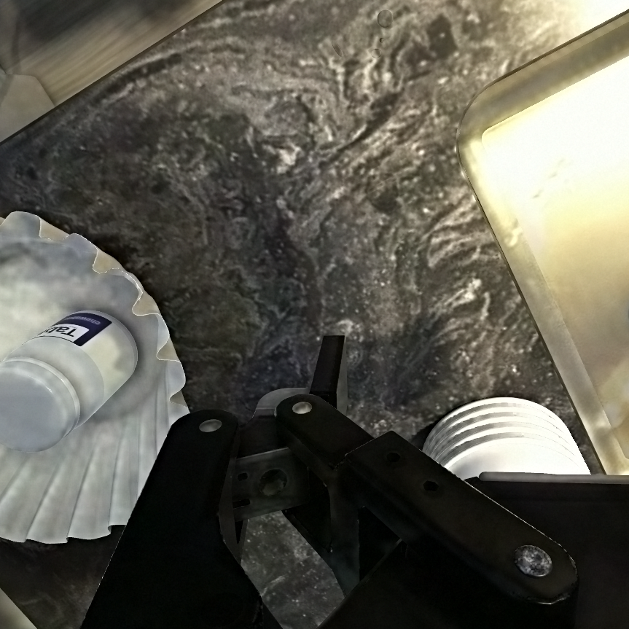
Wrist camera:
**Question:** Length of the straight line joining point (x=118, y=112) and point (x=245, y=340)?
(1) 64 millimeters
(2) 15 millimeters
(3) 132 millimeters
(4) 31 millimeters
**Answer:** (3) 132 millimeters

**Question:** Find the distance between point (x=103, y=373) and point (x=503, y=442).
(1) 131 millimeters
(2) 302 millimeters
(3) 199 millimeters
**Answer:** (3) 199 millimeters

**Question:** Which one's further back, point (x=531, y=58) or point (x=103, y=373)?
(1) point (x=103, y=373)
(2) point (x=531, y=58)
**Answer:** (1) point (x=103, y=373)

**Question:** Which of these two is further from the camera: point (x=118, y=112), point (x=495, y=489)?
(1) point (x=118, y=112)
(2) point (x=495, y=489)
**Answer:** (1) point (x=118, y=112)

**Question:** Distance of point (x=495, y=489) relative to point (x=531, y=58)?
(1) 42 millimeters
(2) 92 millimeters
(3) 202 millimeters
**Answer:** (3) 202 millimeters

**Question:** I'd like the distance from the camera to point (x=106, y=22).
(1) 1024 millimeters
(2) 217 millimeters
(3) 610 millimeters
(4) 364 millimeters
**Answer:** (1) 1024 millimeters

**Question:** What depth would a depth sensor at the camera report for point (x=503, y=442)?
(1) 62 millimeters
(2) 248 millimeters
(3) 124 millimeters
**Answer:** (2) 248 millimeters

